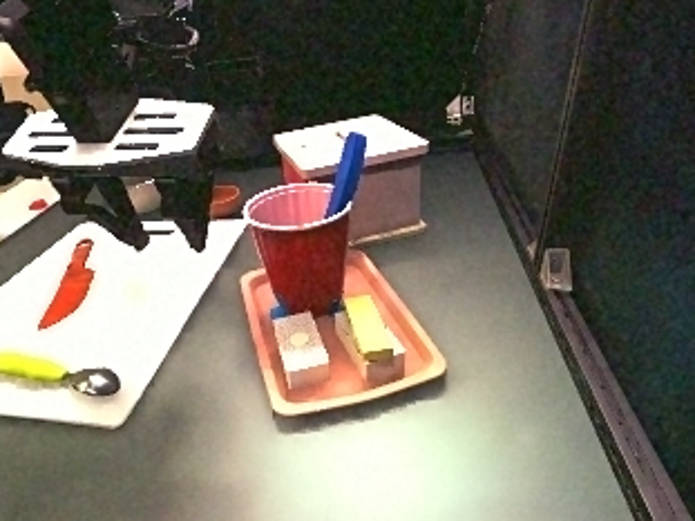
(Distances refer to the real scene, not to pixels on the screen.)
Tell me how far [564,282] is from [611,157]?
0.388ft

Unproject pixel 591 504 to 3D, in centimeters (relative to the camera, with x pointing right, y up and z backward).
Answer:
(14.4, -14.8, -28.4)

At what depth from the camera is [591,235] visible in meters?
0.410

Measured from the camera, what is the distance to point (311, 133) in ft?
1.976

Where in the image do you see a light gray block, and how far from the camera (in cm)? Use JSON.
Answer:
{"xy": [369, 367], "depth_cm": 36.3}

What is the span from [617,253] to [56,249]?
65.2 centimetres

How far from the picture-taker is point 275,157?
2.716 ft

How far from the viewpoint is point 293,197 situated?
0.456 m

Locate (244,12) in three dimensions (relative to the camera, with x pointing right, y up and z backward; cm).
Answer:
(-22.3, 51.4, -96.8)

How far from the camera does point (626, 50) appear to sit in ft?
1.178

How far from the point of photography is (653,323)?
0.314 metres

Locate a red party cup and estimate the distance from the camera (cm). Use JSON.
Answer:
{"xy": [302, 260], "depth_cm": 39.0}

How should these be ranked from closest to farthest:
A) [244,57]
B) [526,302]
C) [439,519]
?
[439,519] → [526,302] → [244,57]

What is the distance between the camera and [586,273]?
417 mm

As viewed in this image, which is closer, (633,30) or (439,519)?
(439,519)

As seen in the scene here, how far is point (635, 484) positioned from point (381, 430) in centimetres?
15.2

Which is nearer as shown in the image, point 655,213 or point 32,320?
point 655,213

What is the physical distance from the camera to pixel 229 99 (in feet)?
2.780

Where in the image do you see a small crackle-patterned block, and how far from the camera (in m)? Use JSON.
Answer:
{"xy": [298, 332], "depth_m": 0.396}

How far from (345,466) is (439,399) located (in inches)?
3.68
